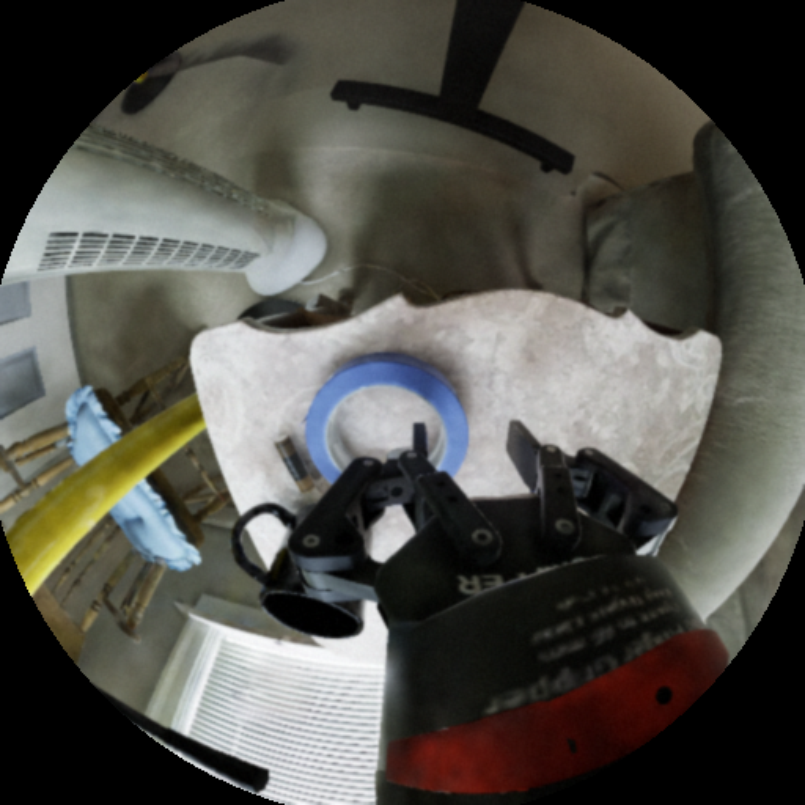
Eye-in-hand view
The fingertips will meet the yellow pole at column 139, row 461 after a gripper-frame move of 0.369 m left, 0.077 m down and 0.044 m forward.
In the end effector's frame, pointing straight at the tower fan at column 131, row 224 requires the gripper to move up.
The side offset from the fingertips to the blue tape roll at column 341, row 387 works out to 0.075 m left.
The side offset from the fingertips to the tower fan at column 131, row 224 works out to 0.324 m left.
